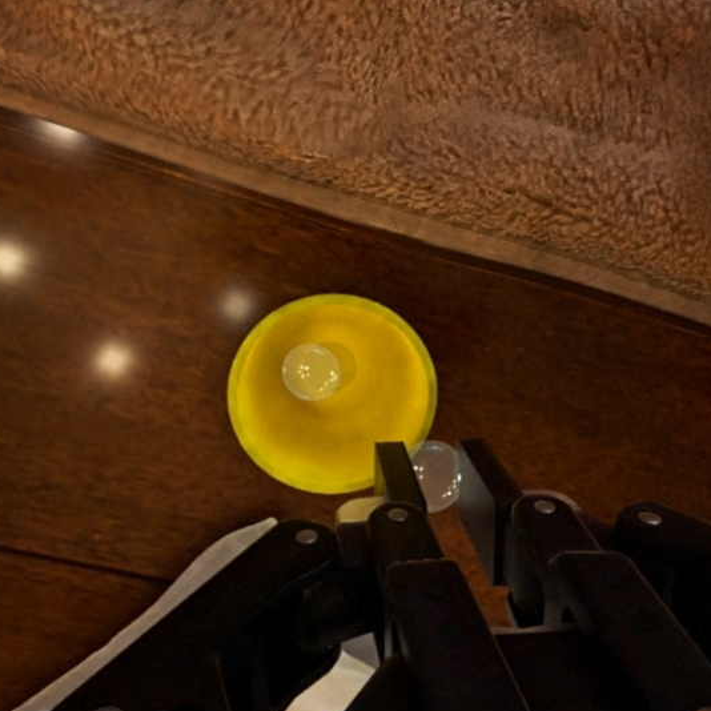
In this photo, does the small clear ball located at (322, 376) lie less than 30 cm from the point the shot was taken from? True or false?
true

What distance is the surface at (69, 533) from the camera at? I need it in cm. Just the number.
22.0

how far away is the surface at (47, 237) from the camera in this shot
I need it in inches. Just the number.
7.6

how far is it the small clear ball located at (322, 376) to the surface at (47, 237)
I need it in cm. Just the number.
9.7

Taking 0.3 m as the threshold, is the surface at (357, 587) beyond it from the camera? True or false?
false

